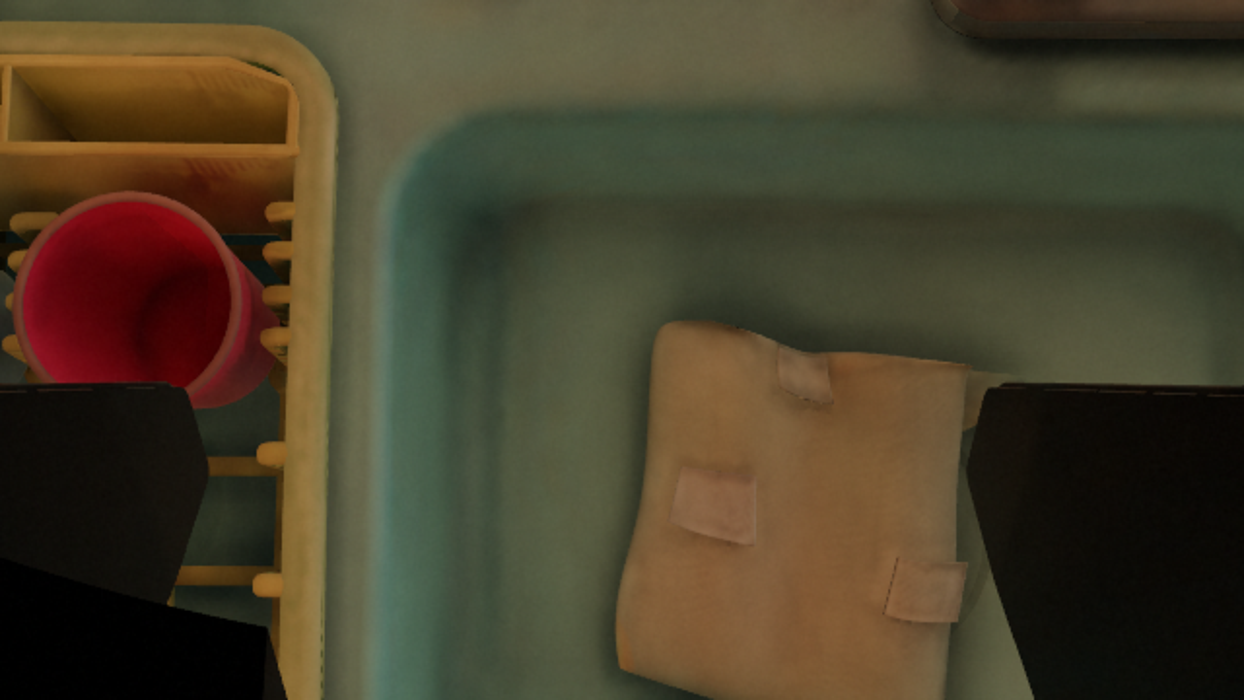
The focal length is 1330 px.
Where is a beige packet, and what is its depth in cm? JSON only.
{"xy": [770, 506], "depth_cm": 29.8}
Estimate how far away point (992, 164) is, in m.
0.292
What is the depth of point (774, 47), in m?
0.268
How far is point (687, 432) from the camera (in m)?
0.300
